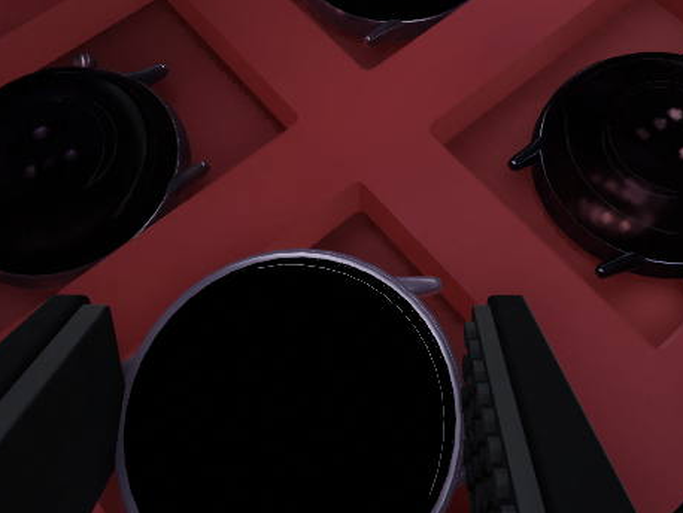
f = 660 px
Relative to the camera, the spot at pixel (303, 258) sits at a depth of 9.1 cm.
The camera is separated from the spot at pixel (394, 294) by 8.8 cm.
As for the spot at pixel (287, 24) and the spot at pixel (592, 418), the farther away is the spot at pixel (287, 24).
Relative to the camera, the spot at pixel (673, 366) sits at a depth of 9.3 cm.
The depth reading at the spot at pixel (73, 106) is 12.1 cm.
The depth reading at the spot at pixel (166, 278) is 10.7 cm.
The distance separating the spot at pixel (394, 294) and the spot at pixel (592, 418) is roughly 3.4 cm.
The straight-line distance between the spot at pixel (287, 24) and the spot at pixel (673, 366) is 8.9 cm.
